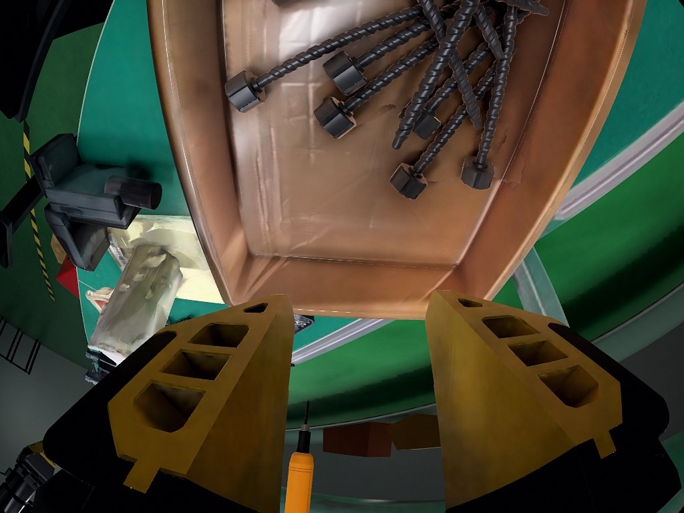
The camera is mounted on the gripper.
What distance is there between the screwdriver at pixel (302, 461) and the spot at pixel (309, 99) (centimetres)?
39.6 centimetres.
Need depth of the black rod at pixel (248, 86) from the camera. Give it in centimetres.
14.7 centimetres.
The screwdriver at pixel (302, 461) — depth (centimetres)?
31.2 centimetres.
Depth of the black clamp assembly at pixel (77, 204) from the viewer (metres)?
0.175 metres.
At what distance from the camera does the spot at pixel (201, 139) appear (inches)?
6.1 inches.
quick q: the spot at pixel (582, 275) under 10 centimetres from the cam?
No.
